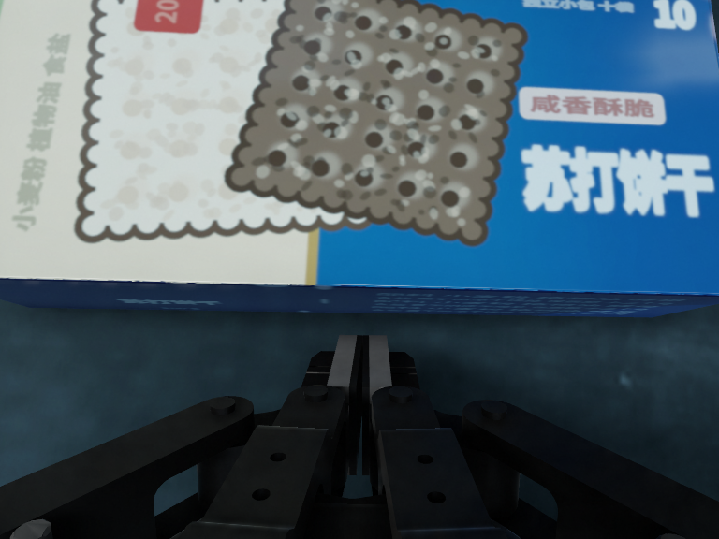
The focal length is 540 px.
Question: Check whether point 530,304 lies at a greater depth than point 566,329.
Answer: Nope.

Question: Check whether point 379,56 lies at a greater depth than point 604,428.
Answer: Nope.

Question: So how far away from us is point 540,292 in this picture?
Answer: 14.0cm.

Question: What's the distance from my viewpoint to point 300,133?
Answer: 14.5cm.

